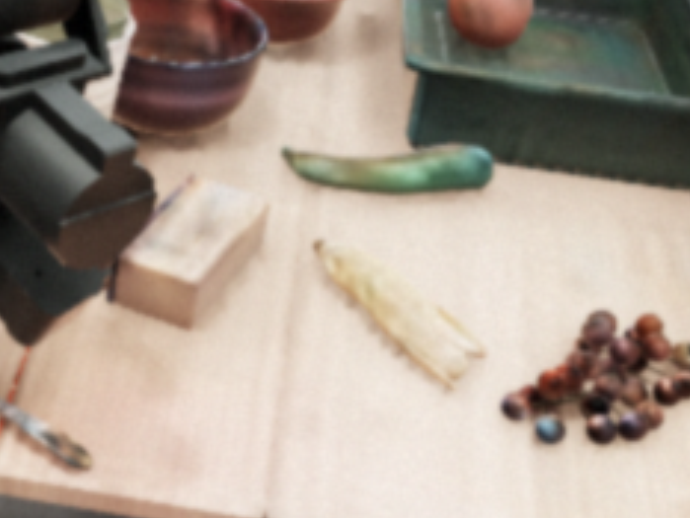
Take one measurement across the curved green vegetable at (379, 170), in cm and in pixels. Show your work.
Real size ≈ 14.4 cm
Edges: (293, 170), (494, 170)
Apparent size = 494 - 293 = 201 px
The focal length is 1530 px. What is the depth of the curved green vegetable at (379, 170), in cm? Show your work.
Distance from the camera = focal length * real size / apparent size = 1530 * 14.4 / 201 = 109.6 cm
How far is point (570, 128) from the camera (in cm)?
112.2
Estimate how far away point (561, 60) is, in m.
1.298
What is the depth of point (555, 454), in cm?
87.5
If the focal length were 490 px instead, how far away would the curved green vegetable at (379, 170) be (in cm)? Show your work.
Distance from the camera = focal length * real size / apparent size = 490 * 14.4 / 201 = 35.1 cm
